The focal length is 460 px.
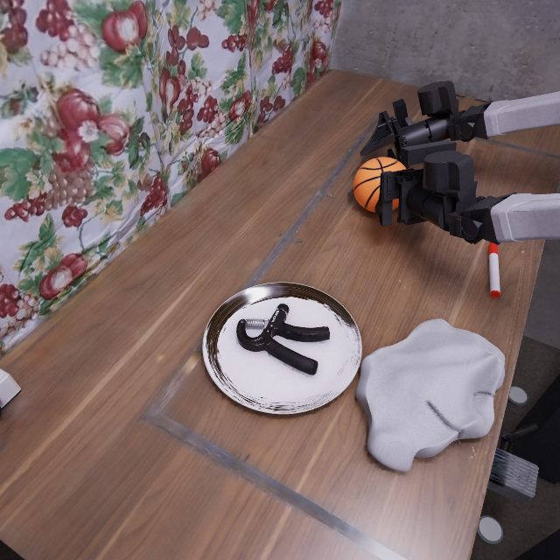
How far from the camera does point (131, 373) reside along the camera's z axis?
29.15 inches

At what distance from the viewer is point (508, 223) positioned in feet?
2.139

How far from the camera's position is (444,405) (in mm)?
633

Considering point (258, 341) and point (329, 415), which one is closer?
point (329, 415)

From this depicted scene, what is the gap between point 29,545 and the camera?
57.3 cm

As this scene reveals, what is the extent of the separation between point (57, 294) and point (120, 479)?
0.365 m

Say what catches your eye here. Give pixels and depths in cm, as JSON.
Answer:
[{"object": "light grey cloth", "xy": [401, 400], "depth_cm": 65.0}]

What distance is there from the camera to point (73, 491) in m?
0.617

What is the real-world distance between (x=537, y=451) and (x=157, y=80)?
144.3 cm

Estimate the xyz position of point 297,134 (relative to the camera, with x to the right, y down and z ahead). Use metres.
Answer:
(0.048, -0.390, 1.246)

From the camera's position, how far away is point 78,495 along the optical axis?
613mm

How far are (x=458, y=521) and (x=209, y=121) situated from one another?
0.911m

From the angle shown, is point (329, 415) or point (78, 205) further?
point (78, 205)

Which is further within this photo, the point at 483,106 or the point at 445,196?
the point at 483,106

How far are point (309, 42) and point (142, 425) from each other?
1181 millimetres

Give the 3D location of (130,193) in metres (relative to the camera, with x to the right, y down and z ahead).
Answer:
(-0.282, -0.163, 0.879)

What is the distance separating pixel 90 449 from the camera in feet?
2.151

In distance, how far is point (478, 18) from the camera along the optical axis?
1.257 metres
